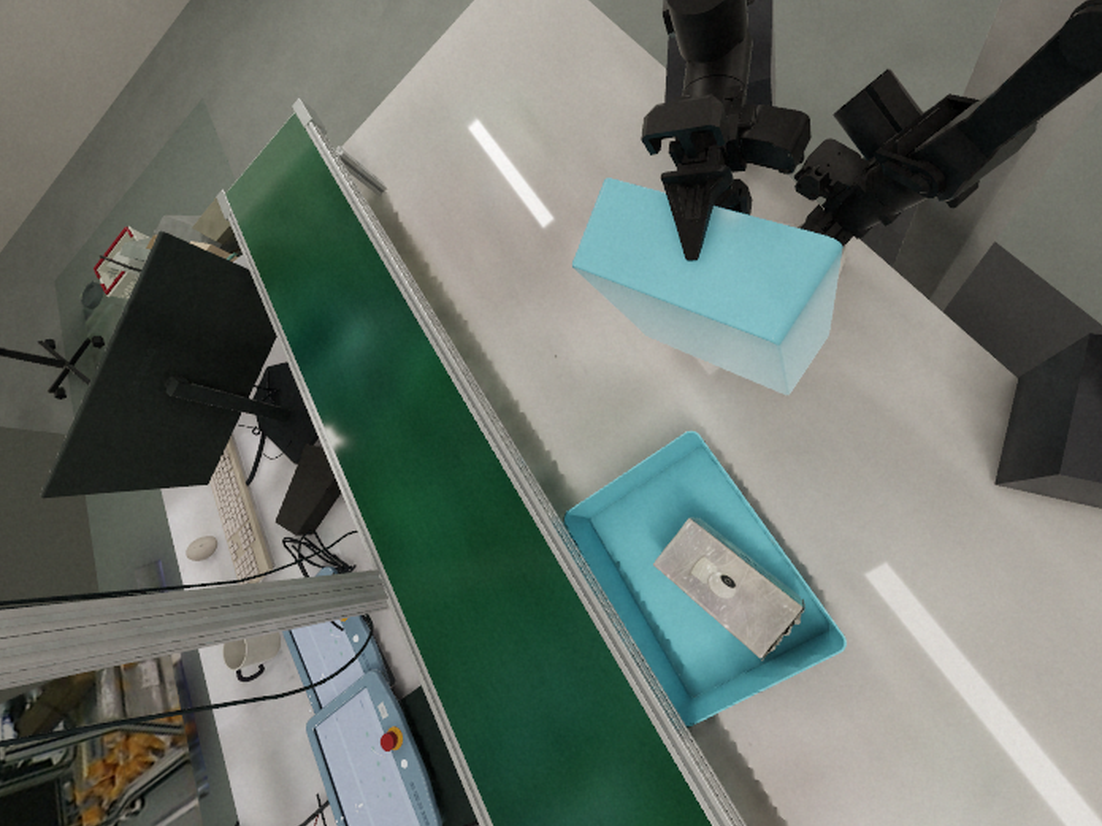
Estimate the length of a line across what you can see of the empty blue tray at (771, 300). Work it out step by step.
Actual span ≈ 29.8 cm
Opposite edges: (585, 230), (830, 324)
Span in the image = √((830 - 585)² + (324 - 230)²) = 262 px
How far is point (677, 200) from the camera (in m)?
0.47
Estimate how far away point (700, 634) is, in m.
0.75
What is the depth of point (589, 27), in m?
1.05
